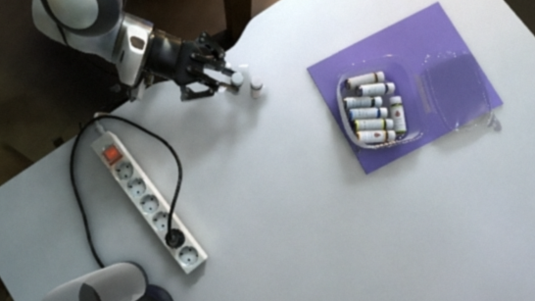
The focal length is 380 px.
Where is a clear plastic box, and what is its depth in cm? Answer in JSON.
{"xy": [469, 112], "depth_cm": 76.3}
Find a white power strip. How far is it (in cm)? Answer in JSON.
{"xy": [143, 189], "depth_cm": 75.9}
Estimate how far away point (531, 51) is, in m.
0.804
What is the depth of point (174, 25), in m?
1.623
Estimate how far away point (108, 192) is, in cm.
78.5
